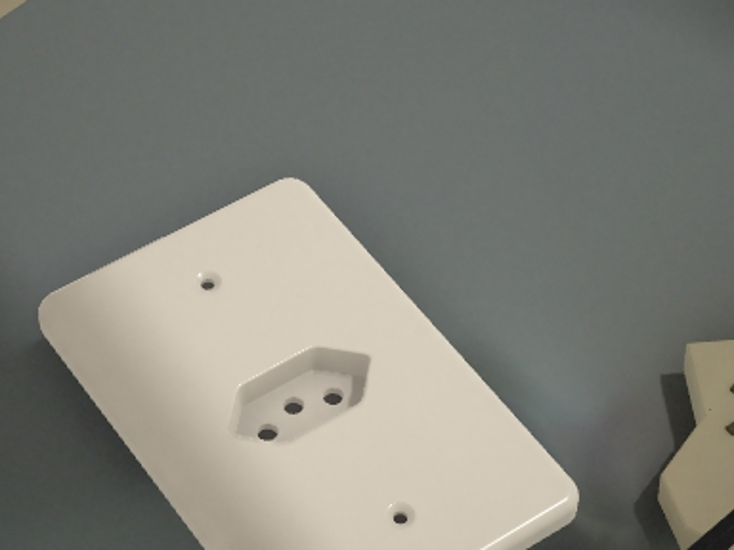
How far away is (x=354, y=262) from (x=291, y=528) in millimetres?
80

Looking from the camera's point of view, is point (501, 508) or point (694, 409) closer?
point (501, 508)

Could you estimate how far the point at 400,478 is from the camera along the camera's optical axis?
503mm

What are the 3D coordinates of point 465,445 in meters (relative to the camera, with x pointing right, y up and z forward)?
(0.023, -0.040, 0.509)

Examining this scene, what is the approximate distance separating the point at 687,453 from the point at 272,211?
123mm

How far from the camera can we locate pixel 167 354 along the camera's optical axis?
1.723 feet

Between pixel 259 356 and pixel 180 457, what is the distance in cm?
3.5

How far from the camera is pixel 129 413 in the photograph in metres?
0.514

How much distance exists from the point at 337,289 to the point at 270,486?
61 millimetres

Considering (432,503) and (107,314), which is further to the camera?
(107,314)

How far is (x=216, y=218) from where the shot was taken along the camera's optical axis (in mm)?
553

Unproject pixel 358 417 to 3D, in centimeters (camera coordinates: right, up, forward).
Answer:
(-0.2, -3.4, 51.4)

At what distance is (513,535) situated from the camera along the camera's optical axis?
49.4 centimetres

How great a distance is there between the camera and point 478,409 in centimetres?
51.6

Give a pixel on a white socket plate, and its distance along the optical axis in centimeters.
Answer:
[308,384], 53.0 centimeters

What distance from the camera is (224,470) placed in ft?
1.653

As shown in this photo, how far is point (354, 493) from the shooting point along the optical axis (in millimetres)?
500
